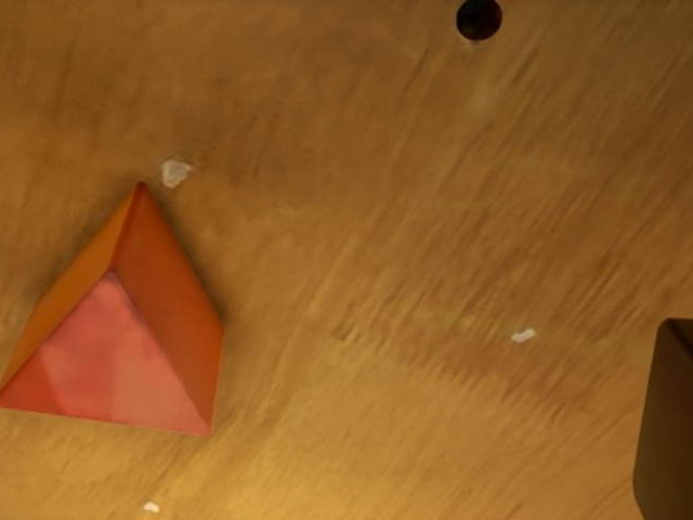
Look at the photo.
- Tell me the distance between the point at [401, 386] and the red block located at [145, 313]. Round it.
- Around 9 cm, point to point.
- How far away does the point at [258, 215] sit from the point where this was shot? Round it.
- Close to 22 cm.
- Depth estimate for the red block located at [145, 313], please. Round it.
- Somewhere near 19 cm.
